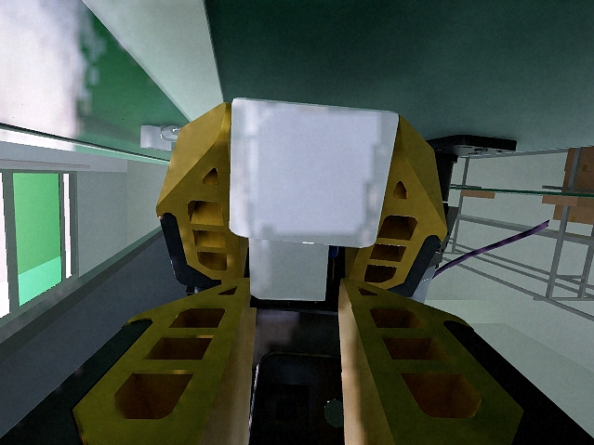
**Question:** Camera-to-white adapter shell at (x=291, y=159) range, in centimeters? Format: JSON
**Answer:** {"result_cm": 6.6}

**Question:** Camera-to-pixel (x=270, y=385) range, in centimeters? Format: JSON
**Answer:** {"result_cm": 11.6}

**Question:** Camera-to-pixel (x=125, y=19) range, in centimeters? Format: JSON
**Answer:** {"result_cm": 11.1}

